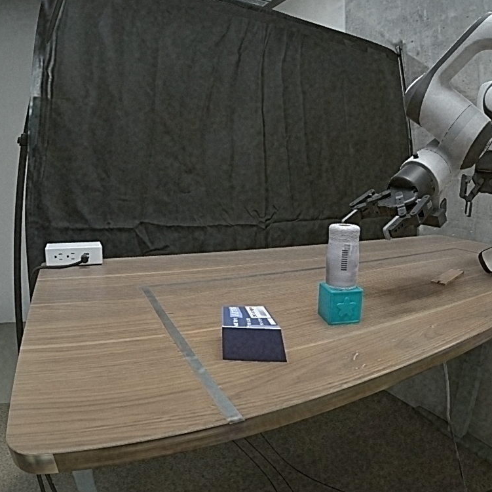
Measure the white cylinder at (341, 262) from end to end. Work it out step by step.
True size: about 9.9 cm
Opposite edges: (341, 289), (343, 224)
Apparent size = sqrt((343 - 341)^2 + (289 - 224)^2) = 65 px
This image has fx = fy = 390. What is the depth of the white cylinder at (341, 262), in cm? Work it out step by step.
Distance = focal length * true size / apparent size = 390 * 9.9 / 65 = 59.4 cm
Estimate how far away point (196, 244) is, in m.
1.161
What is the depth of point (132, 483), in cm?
111.6
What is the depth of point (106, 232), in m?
1.008
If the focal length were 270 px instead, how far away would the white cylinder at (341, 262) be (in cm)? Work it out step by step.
Distance = focal length * true size / apparent size = 270 * 9.9 / 65 = 41.1 cm
